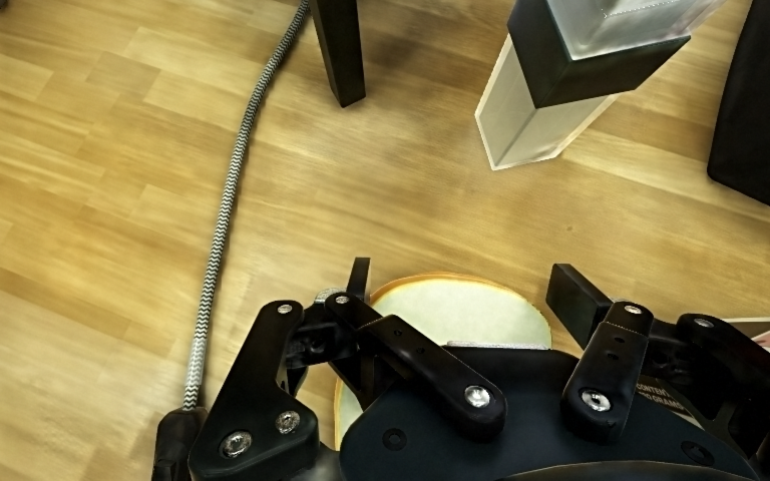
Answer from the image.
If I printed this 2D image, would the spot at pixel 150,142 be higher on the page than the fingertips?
yes
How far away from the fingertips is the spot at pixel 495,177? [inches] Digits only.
3.1
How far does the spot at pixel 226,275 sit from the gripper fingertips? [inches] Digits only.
5.4
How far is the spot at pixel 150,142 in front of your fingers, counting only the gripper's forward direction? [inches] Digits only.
2.8
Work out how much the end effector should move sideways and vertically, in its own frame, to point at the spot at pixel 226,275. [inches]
5.3 left and 0.7 down
